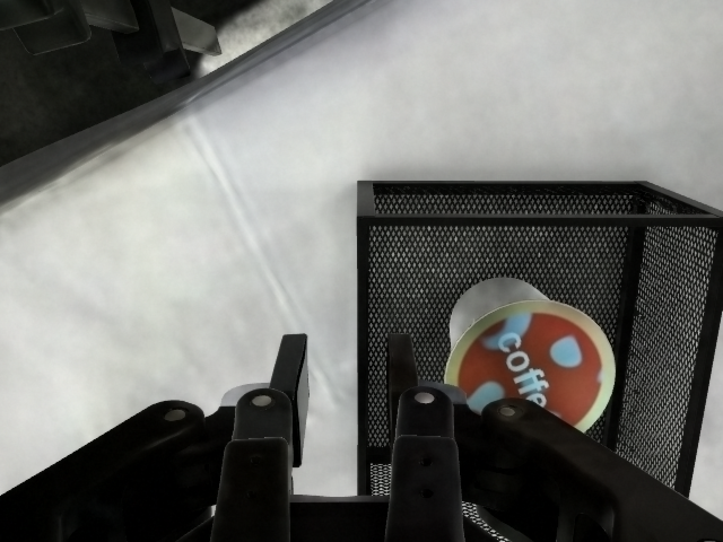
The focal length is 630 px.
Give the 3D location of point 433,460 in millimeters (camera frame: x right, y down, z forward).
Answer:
(13, 34, 113)

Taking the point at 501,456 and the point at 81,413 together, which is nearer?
the point at 501,456

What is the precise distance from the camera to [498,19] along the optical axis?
20.2 centimetres

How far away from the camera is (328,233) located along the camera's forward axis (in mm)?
223

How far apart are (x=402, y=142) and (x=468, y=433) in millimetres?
110

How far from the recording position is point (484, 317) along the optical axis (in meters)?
0.182

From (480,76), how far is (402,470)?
0.467ft

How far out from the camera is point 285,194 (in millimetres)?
219

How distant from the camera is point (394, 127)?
212mm

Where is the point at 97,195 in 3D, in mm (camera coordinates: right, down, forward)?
(-92, -26, 220)

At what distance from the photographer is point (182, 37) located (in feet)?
1.001

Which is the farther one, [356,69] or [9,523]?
[356,69]

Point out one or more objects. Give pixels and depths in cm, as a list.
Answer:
- black mesh box (714, 297): 17.0 cm

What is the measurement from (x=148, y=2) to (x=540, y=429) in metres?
0.213

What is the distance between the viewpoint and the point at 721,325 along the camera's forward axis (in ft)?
0.766

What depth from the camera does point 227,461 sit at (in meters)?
0.113

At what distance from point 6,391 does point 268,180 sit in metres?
0.133

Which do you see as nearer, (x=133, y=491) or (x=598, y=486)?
(x=598, y=486)
